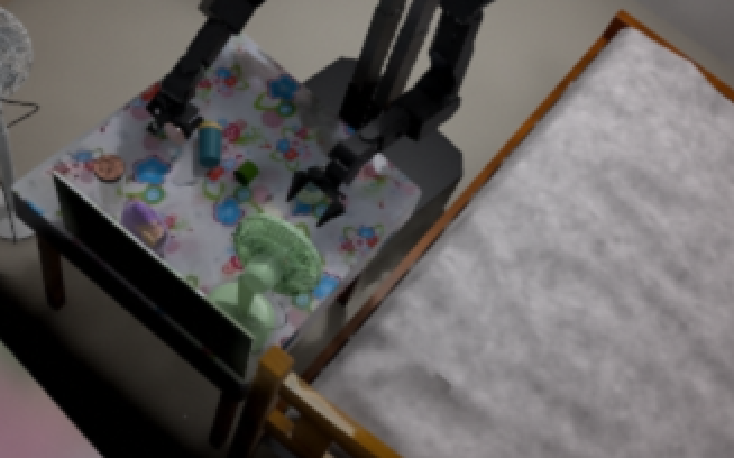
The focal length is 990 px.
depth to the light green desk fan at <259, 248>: 2.2 meters
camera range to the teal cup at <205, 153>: 2.5 meters
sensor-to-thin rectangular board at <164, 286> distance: 2.2 meters
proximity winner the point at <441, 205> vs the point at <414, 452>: the point at <414, 452>
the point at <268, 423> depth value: 2.5 meters
